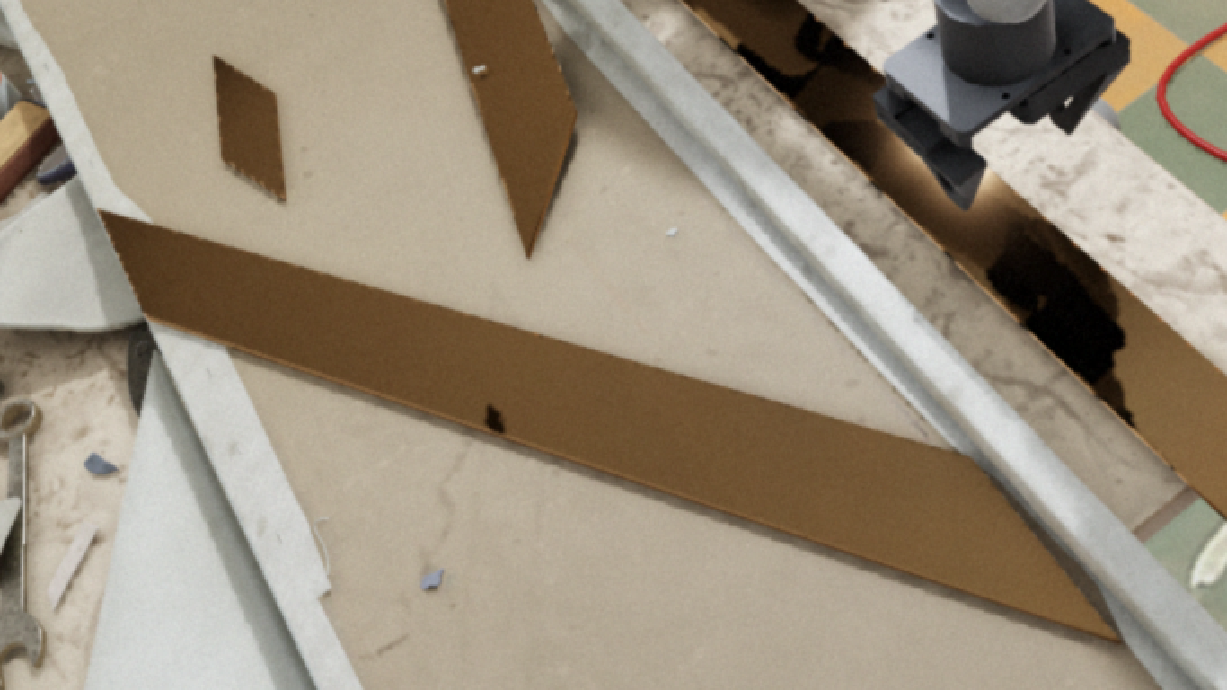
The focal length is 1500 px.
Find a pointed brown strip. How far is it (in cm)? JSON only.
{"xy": [530, 139], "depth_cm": 93.2}
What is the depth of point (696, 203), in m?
0.885
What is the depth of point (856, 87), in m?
0.990
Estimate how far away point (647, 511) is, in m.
0.773
